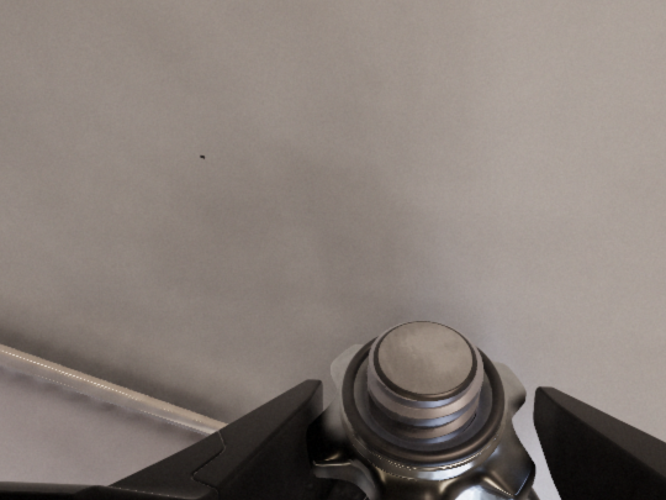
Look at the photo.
What's the camera's distance to the point at (144,220)? (Unit: cm) Leave out the unit.
13.5
Tell me how far into the scene the silver dumbbell bar at (432,388) sits, measured from the camera. (Unit: cm) Leave out the unit.
7.4
Give me the depth of the silver collar nut at (373,451). (Unit: cm) Leave out the unit.
7.6
Answer this for the image: the point at (79,361) closer to the camera than the point at (36,167)?
No.
Estimate the camera's range to the point at (165,33). (Unit: cm) Leave out the unit.
11.1
